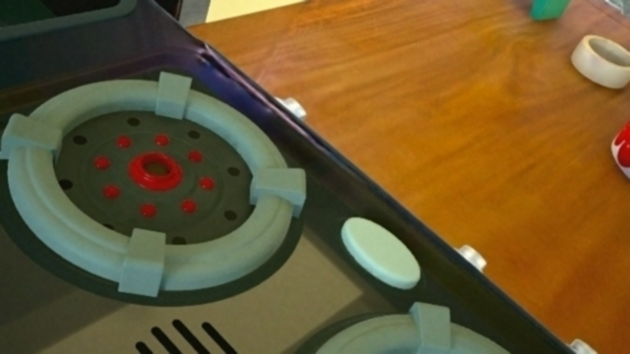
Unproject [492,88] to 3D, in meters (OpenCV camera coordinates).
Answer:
(0.104, -0.052, 0.403)

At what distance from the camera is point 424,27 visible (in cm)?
43.4

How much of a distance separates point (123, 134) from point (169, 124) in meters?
0.017

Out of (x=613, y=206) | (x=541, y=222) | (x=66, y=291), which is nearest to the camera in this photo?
(x=66, y=291)

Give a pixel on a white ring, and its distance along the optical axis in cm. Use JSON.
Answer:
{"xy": [608, 68], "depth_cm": 44.3}

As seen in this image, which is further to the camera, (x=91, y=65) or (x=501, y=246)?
(x=501, y=246)

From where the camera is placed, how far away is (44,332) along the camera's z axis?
161 millimetres

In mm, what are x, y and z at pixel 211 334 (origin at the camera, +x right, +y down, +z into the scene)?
(-26, 40, 174)

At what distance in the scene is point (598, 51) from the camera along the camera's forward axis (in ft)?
1.559

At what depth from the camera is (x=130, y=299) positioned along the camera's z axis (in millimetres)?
174

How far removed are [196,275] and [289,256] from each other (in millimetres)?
33

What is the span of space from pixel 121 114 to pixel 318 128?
0.389 feet

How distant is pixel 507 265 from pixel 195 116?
14.8 cm

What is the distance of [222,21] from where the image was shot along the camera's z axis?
1.196 feet

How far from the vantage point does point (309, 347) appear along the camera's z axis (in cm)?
17.9

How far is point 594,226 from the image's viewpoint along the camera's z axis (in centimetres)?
33.2

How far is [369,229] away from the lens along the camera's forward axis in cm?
21.4

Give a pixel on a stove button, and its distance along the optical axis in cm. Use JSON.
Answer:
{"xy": [374, 254], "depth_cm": 20.7}

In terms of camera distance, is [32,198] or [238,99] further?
[238,99]
